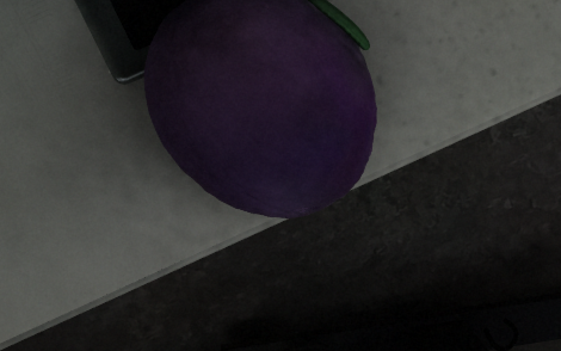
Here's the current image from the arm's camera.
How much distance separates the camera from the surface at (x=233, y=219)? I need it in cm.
That's 30.9 cm.
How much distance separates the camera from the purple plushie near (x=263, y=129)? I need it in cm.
That's 24.2 cm.
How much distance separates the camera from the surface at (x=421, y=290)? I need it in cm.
That's 124.8 cm.
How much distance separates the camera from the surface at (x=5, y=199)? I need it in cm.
That's 30.2 cm.
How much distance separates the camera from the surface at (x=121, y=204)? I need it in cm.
That's 30.5 cm.
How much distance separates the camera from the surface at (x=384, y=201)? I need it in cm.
That's 122.0 cm.
